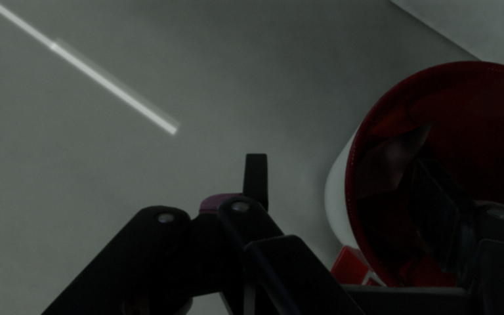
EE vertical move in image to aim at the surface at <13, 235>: down
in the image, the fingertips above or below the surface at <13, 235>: above
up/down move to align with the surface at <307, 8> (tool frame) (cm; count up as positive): 4.5
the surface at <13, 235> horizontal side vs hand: left
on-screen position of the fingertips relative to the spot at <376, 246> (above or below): above
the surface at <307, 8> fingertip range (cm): 14.8
